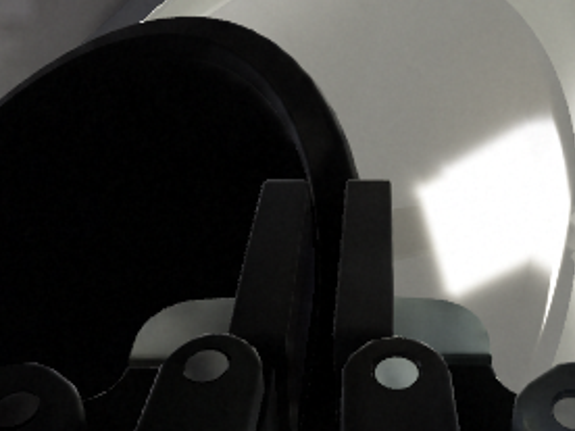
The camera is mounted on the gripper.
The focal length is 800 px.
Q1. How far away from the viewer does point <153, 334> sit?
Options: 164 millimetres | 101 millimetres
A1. 101 millimetres

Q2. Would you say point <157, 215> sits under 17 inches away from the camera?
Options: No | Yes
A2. Yes

